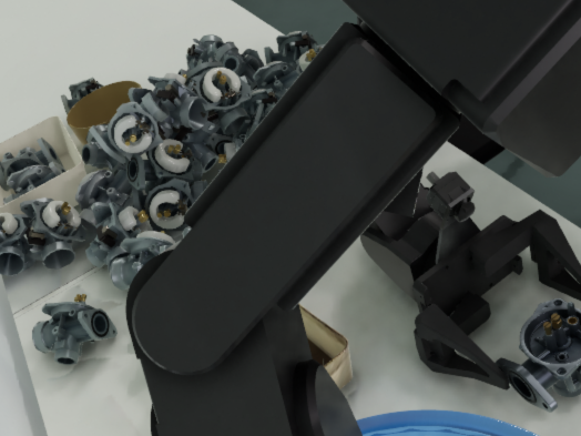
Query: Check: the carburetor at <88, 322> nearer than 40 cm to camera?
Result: no
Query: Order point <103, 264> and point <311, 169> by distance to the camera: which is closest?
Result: point <311, 169>
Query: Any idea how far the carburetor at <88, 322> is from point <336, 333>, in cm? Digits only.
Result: 26.8
